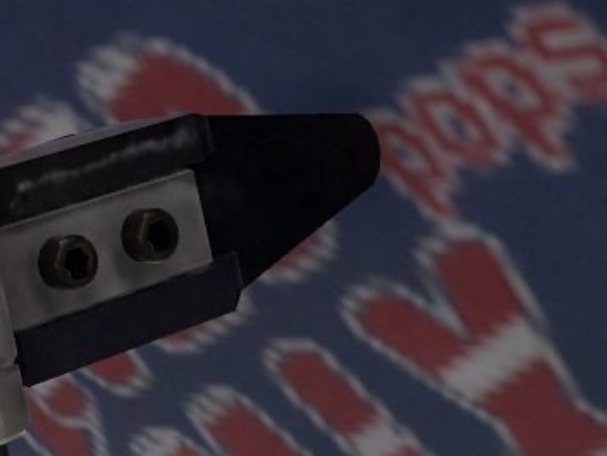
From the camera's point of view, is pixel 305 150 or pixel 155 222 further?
pixel 305 150

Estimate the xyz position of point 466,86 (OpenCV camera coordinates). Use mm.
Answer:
(18, -16, 253)

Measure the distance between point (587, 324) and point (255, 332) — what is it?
59 millimetres

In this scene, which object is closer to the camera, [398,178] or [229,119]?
[229,119]

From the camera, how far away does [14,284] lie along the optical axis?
0.676 feet

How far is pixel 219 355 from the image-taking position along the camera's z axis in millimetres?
323

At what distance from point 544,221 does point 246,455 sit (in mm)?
92

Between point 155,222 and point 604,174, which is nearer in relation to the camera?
point 155,222

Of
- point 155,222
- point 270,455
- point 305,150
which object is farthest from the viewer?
point 270,455

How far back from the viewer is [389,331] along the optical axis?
0.295m

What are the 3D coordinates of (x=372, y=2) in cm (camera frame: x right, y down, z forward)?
(0.8, -2.5, 25.2)

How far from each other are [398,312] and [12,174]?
0.310ft

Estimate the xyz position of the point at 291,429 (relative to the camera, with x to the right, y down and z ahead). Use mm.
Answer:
(-2, 29, 326)

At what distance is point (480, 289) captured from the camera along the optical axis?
10.93 inches

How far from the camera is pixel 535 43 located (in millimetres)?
242

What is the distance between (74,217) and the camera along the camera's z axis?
0.211m

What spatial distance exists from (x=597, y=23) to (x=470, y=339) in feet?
0.208

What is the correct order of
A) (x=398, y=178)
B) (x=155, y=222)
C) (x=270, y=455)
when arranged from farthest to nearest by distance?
(x=270, y=455) → (x=398, y=178) → (x=155, y=222)

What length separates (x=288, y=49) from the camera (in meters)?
0.266

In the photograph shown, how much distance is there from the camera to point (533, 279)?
27.0 centimetres

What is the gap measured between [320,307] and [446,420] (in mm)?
23

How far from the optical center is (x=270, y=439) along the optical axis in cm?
33.2
